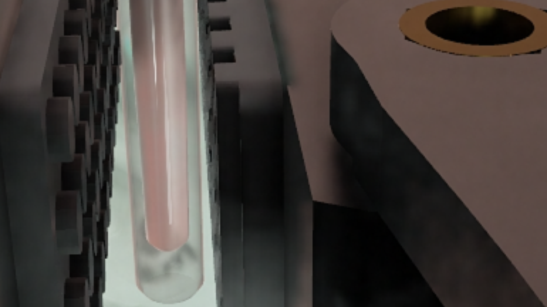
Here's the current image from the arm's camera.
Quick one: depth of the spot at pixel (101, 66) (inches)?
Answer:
3.5 in.
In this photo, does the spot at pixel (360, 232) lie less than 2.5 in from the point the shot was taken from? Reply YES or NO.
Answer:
YES.
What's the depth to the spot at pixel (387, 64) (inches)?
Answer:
1.7 in.
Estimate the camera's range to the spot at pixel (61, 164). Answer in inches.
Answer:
2.5 in.
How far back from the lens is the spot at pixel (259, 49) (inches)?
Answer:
2.3 in.
